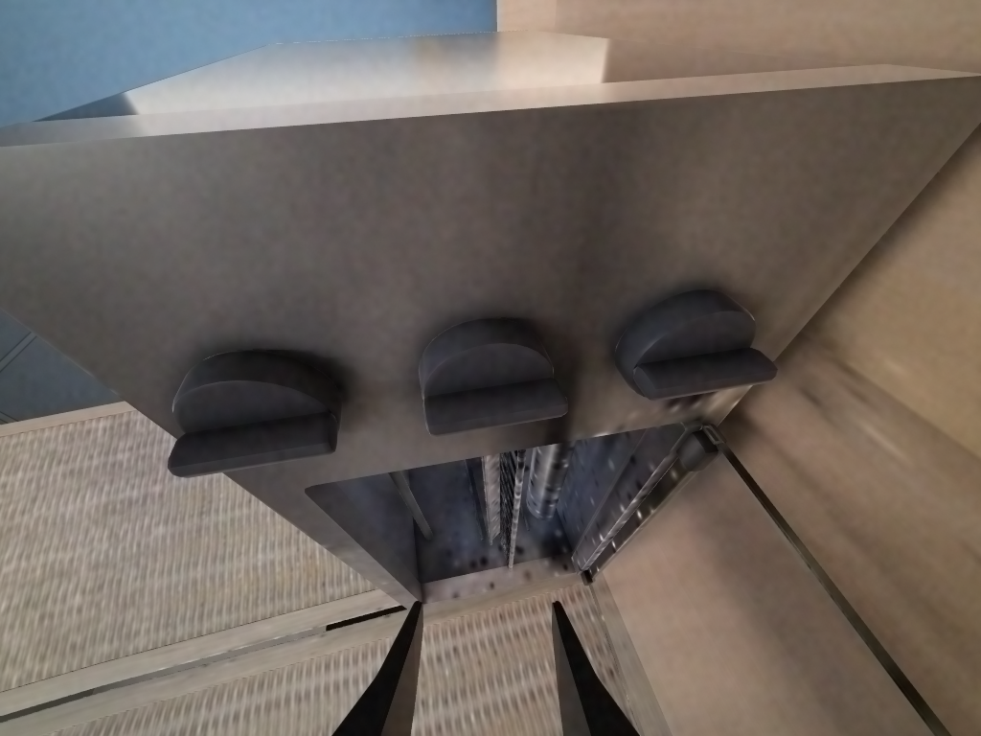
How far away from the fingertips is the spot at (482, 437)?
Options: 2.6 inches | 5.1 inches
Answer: 2.6 inches
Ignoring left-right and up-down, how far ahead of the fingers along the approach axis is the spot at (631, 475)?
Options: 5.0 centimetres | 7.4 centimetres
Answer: 7.4 centimetres
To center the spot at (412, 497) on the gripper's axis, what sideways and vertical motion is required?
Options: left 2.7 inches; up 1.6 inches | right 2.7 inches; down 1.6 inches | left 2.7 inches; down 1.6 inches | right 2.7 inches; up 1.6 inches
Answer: left 2.7 inches; down 1.6 inches
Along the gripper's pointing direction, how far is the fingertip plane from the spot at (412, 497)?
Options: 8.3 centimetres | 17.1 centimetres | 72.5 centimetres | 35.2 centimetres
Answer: 17.1 centimetres
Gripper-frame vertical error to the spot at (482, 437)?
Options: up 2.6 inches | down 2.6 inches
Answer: up 2.6 inches
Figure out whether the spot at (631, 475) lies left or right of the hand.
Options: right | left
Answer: right
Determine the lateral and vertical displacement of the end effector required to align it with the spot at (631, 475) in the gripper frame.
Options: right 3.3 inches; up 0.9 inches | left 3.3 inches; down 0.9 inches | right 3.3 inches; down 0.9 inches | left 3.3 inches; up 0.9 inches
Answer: right 3.3 inches; up 0.9 inches
